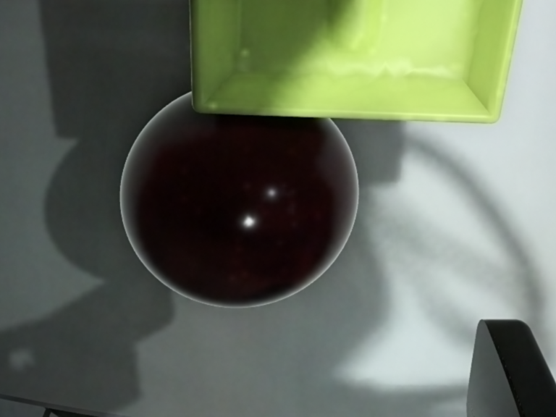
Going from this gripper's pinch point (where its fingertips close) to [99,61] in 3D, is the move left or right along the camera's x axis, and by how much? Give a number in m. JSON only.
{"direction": "left", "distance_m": 0.032}

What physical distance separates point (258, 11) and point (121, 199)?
2.14 inches

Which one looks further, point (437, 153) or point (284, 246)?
point (437, 153)

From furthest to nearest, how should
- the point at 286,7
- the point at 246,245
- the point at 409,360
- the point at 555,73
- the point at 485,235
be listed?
the point at 409,360, the point at 485,235, the point at 555,73, the point at 246,245, the point at 286,7

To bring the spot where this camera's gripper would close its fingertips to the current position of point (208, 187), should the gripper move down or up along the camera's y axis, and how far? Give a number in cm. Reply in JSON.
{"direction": "up", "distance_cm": 2.3}

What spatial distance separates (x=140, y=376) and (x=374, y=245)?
8.6 cm

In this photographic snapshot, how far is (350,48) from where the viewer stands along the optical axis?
120 mm

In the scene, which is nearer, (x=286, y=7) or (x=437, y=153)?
(x=286, y=7)

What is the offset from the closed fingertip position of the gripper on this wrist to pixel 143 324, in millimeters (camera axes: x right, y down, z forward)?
(-28, 16, 92)

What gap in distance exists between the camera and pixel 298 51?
121 mm

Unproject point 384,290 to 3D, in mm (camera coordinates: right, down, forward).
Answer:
(31, 24, 205)

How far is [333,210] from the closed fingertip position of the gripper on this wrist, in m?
0.038

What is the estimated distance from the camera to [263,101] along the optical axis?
0.400ft

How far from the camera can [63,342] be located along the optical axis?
0.712 feet

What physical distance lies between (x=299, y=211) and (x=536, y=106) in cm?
7.7

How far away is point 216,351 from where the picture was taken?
0.217m

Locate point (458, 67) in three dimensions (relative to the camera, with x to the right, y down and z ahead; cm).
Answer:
(3.1, -2.4, 12.2)

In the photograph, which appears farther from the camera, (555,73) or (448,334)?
(448,334)

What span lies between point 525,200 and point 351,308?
2.31 inches

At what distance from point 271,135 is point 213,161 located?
13 millimetres

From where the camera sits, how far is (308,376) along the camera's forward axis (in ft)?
0.726

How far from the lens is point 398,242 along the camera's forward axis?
0.648 ft

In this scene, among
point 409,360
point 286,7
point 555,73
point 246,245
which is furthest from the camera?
point 409,360

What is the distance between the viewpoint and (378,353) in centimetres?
21.6

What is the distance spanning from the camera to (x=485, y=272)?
0.661 ft

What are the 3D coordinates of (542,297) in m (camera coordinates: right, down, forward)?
(0.078, 0.026, 0.205)

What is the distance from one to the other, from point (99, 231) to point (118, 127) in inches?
1.26
